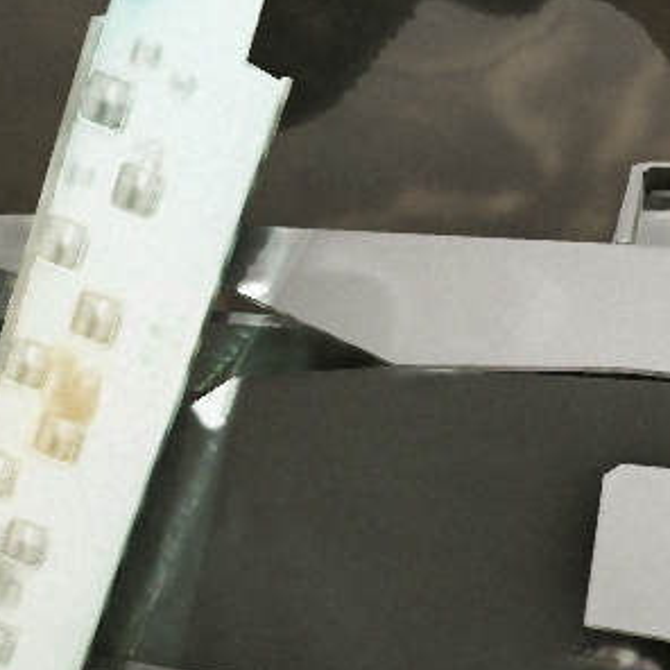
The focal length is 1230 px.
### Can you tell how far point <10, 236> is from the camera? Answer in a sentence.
The depth is 9.9 inches.

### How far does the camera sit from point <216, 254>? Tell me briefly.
Looks like 9.0 inches.

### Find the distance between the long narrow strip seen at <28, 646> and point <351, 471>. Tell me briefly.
3.2 inches

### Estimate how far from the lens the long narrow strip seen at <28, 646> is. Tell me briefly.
About 9.9 inches.

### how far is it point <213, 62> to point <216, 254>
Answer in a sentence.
They're about 1.3 inches apart.

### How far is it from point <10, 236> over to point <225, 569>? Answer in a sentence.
I'd say 3.2 inches.

